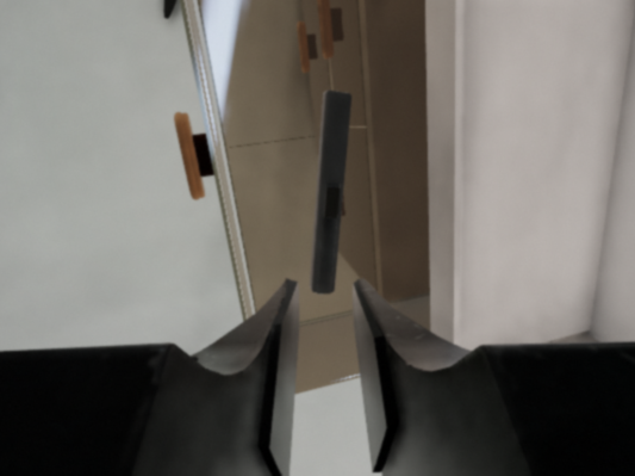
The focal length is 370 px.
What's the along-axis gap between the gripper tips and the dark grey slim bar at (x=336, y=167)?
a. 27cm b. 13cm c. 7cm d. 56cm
c. 7cm
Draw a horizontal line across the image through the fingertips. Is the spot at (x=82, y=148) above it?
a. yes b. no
a. yes
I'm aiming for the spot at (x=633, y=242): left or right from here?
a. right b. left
a. right
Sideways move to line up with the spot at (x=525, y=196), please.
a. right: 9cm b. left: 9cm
a. right: 9cm
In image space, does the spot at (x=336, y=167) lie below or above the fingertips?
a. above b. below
a. above
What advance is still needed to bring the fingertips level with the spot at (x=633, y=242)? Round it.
2cm.
